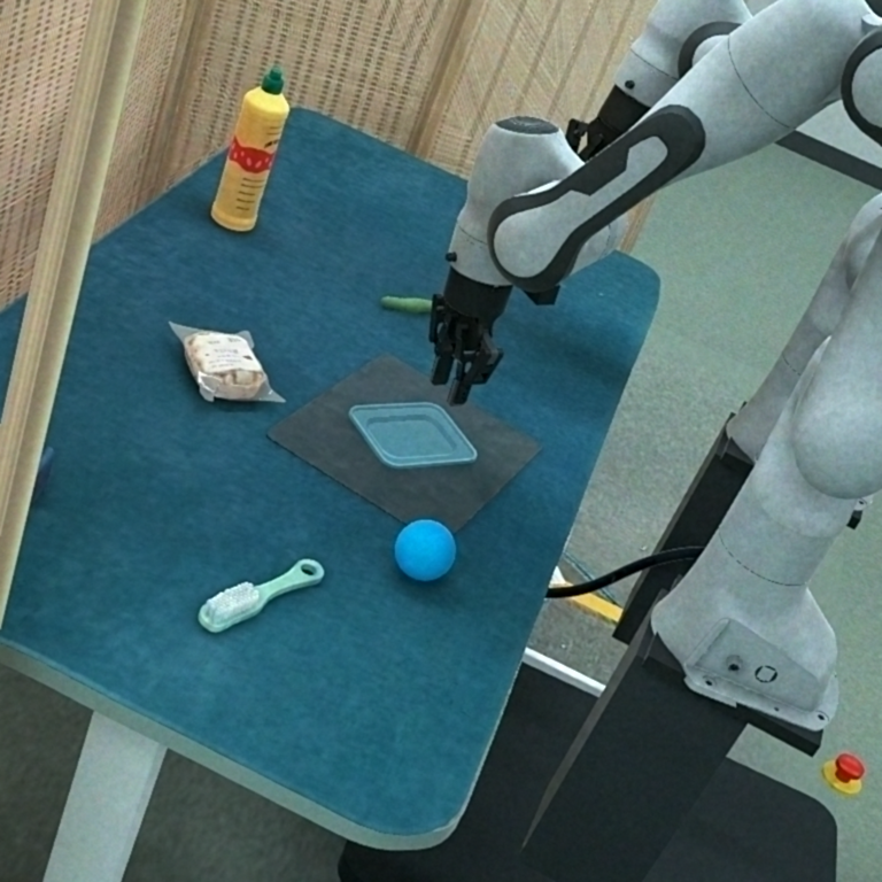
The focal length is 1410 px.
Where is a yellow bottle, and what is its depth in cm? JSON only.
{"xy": [253, 171], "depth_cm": 194.0}
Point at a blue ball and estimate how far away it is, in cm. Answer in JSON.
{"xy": [425, 541], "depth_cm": 147.2}
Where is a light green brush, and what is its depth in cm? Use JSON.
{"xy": [215, 613], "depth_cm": 133.3}
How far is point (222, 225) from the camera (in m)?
1.993
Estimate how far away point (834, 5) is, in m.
1.262
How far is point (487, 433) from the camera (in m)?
1.788
